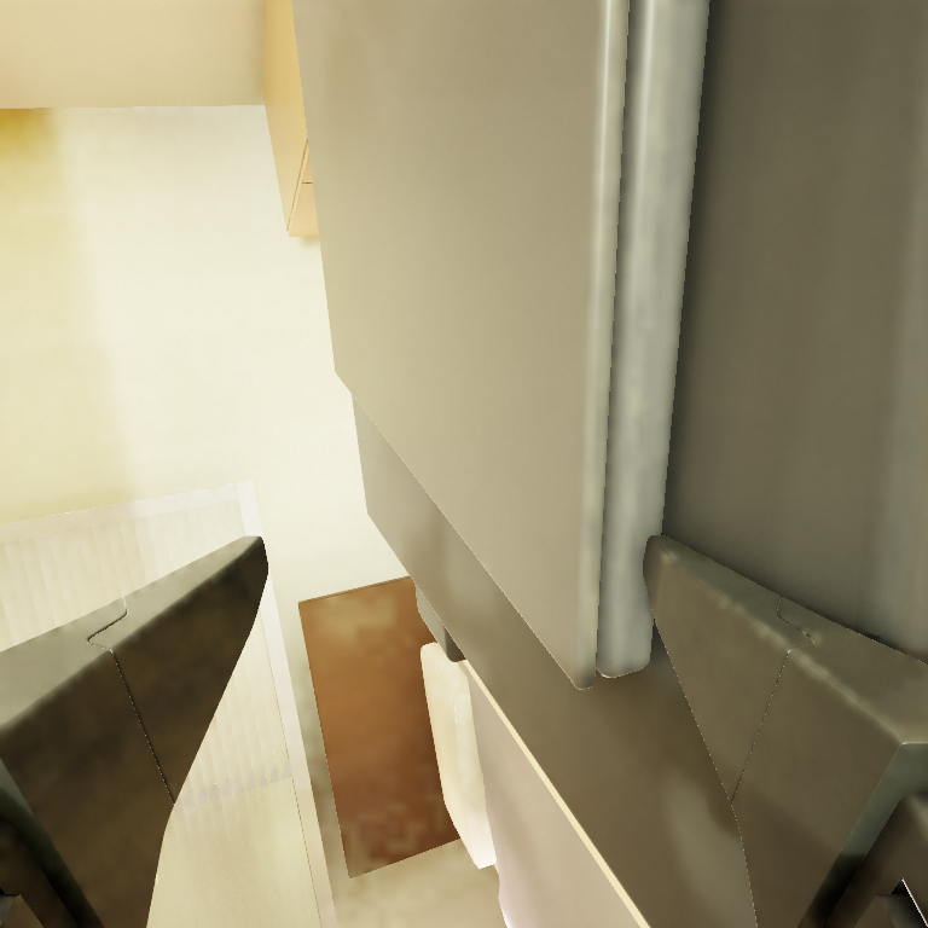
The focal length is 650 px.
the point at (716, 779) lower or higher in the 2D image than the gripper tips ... lower
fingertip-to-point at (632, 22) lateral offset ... 1.2 in right
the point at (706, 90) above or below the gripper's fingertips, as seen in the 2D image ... above
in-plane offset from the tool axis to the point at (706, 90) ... 1.8 in right, 3.5 in up
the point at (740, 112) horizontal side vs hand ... right
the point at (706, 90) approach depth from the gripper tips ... 0.8 in
